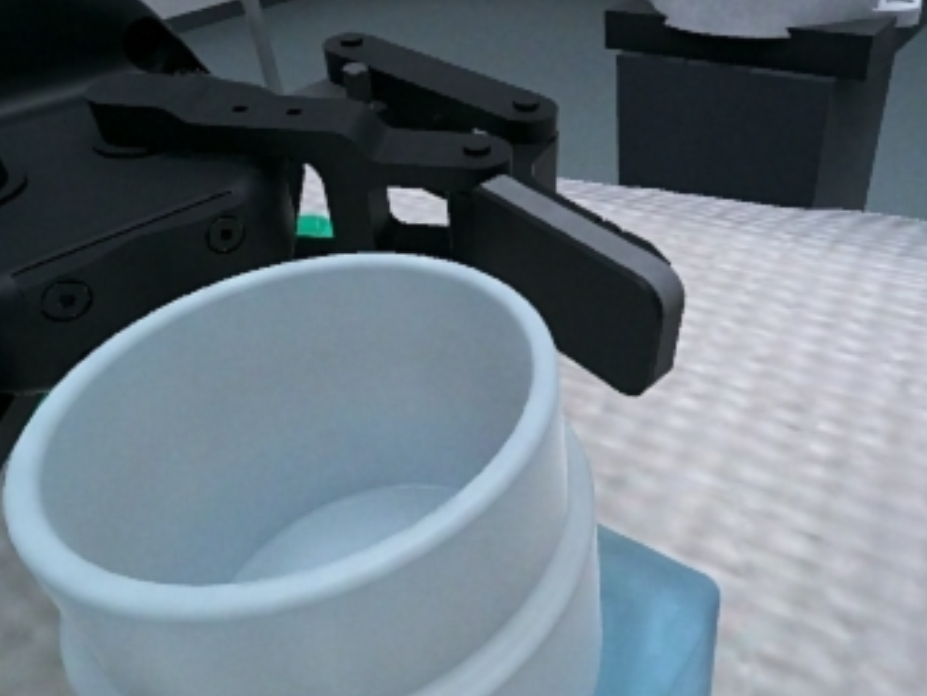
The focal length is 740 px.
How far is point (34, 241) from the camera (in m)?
0.102
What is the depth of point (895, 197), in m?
1.788
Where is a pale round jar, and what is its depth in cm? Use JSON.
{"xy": [404, 462], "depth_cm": 9.8}
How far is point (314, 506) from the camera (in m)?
0.097
